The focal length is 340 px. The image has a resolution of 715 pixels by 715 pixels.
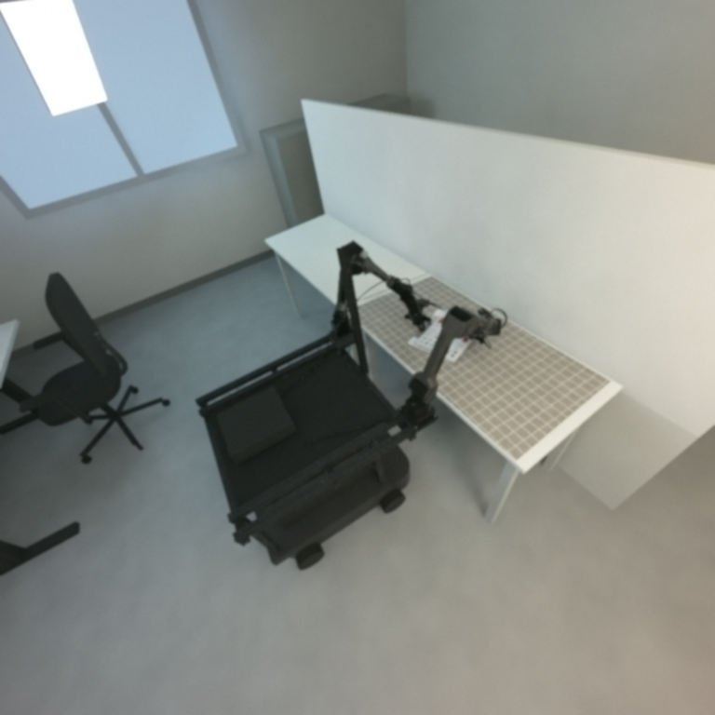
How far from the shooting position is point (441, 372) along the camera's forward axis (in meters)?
1.458

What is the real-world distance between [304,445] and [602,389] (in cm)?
117.9

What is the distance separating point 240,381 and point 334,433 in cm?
55.9

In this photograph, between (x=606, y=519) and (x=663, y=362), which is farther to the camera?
(x=606, y=519)

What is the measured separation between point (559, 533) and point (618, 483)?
14.41 inches

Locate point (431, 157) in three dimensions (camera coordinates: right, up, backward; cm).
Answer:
(33.7, 91.0, -153.1)

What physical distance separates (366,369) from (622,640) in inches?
59.37

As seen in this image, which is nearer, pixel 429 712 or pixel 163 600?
pixel 429 712

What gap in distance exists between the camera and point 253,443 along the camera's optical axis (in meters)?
1.298

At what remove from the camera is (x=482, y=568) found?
5.197 feet

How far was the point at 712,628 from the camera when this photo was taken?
1342 mm

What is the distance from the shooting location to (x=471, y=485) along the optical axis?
1848mm

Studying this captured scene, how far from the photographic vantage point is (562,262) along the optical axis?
4.103 ft

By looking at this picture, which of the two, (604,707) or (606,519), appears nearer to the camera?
(604,707)

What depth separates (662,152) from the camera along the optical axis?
6.637ft

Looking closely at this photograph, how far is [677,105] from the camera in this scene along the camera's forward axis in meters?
1.879

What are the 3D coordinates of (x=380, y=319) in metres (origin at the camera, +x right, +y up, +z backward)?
(0.119, 0.197, -1.752)
